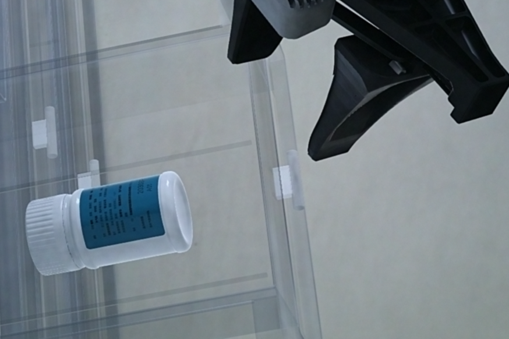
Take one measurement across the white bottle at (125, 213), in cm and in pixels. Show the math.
True size ≈ 3.6 cm
Opposite edges: (119, 182), (135, 260)
Size in pixels = √((135 - 119)² + (260 - 182)²) = 80 px
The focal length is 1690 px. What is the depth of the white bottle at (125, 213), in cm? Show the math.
Depth = focal length · true size / size in pixels = 1690 · 3.6 / 80 = 76.0 cm
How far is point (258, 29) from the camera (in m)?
0.721
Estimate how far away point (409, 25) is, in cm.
63.6
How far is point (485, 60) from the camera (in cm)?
64.4
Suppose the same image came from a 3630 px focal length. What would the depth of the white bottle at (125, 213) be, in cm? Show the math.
Depth = focal length · true size / size in pixels = 3630 · 3.6 / 80 = 163.3 cm
